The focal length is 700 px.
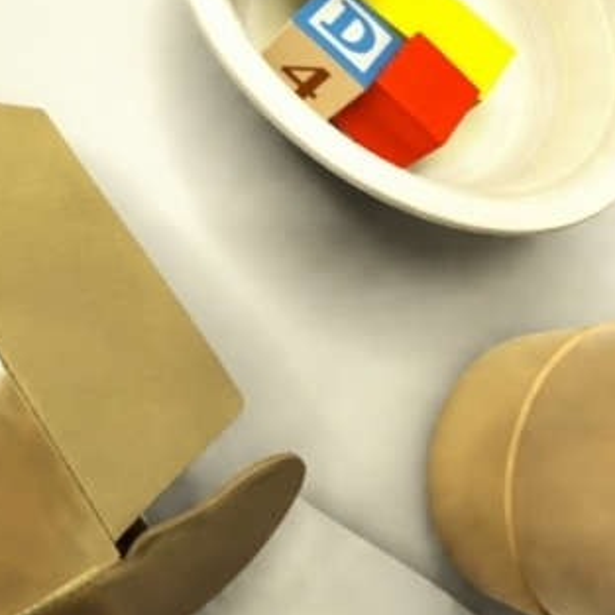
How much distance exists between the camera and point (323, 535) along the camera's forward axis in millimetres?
205

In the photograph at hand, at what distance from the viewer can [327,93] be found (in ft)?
0.668

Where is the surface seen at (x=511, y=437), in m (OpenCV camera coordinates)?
(0.056, 0.033, 0.181)

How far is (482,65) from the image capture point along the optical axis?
0.213 m

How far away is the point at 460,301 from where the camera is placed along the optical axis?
0.238 meters

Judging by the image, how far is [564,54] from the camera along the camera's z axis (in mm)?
231

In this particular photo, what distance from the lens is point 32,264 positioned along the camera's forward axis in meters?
0.137

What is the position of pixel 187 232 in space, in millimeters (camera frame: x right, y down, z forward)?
(-36, -23, 213)

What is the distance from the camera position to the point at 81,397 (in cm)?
12.5

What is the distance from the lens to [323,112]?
8.30 inches

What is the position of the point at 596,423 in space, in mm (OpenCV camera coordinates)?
(68, 24, 153)

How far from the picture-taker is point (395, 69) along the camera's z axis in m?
0.197
